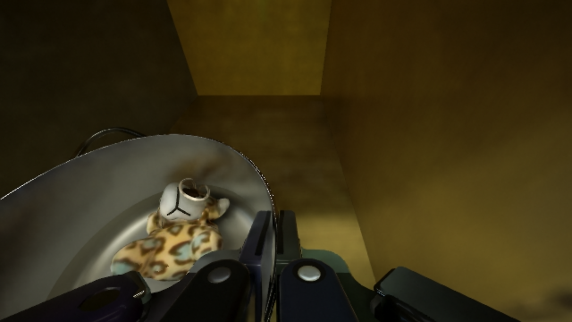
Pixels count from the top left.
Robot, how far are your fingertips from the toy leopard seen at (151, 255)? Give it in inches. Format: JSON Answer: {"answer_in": 2.6}
